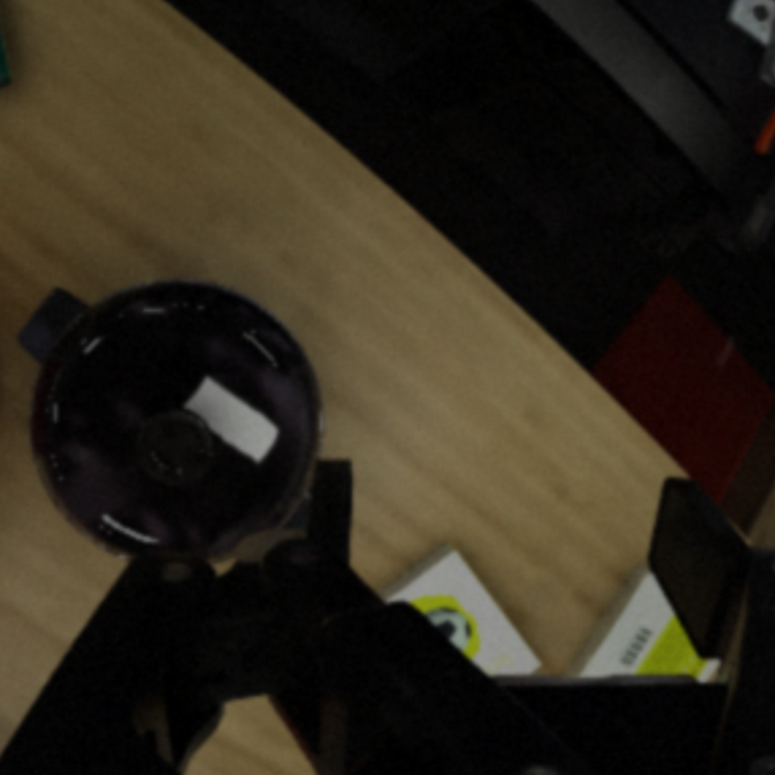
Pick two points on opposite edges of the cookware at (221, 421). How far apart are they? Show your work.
Real size ≈ 12.6 cm
Edge pixels: (29, 421), (325, 421)
Size in the image = 325 − 29 = 296 px
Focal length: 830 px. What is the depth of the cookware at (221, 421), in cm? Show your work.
Distance = focal length × real size ÷ size in the image = 830 × 12.6 ÷ 296 = 35.3 cm
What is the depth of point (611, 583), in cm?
49.2
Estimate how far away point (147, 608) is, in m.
0.105
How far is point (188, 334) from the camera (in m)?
0.320
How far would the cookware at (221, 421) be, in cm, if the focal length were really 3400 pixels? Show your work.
Distance = focal length × real size ÷ size in the image = 3400 × 12.6 ÷ 296 = 144.7 cm
